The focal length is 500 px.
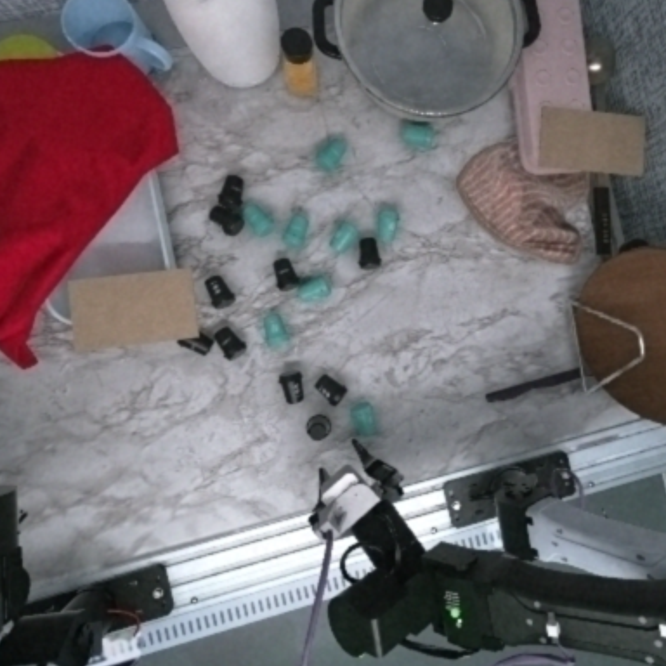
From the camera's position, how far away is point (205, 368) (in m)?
0.761

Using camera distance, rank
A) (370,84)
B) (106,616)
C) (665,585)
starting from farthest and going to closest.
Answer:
(106,616), (370,84), (665,585)

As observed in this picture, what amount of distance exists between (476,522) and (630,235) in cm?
54.2

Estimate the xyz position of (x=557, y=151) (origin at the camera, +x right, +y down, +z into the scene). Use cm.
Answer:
(33.6, -26.8, 67.3)

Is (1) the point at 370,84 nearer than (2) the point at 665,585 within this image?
No

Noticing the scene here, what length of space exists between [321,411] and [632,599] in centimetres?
45.8

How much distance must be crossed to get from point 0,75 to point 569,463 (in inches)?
37.27

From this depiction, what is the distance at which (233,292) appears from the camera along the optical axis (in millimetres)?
757

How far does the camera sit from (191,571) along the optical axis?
0.765m

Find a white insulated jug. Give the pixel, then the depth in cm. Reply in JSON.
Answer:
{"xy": [215, 26], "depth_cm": 59.1}

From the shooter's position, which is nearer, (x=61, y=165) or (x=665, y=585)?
(x=665, y=585)

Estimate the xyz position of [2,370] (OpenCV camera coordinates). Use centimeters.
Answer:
(-44.2, 4.6, 77.0)

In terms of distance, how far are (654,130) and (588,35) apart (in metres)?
0.229

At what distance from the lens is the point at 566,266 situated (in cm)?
73.9

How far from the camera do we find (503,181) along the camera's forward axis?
0.731 metres

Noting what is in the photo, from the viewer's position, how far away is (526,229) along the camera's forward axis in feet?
2.356

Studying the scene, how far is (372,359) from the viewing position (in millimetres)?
752

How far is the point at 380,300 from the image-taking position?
75.0 centimetres
